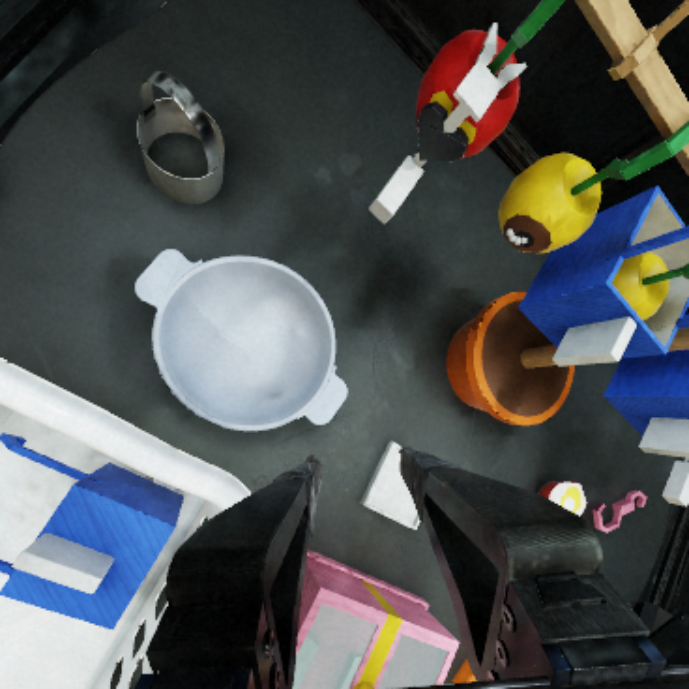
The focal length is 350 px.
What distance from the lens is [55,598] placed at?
0.16m

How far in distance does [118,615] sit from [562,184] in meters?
0.32

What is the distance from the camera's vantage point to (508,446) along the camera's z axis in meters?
0.38

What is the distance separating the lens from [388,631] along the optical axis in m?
0.23

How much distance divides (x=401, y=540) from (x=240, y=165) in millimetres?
364

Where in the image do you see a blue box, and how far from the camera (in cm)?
(583, 319), 21.5 cm

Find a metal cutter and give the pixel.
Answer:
(161,122)

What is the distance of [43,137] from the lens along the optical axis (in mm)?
276

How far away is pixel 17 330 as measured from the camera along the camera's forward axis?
0.809 feet

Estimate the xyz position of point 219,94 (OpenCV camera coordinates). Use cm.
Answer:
(-10.0, -19.0, 32.9)

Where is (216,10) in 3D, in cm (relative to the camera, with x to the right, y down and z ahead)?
(-10.2, -25.6, 34.0)

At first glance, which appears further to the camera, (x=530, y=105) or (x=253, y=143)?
(x=530, y=105)

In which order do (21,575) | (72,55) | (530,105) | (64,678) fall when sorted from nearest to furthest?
1. (21,575)
2. (64,678)
3. (72,55)
4. (530,105)

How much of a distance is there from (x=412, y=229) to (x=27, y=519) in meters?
0.39

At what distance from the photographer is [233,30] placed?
343 millimetres

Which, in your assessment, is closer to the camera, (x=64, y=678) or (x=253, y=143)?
(x=64, y=678)

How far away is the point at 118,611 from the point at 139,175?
0.30 metres

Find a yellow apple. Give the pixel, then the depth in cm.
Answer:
[566,208], 18.9 cm

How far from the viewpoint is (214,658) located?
54 mm

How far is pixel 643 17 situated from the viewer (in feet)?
1.03
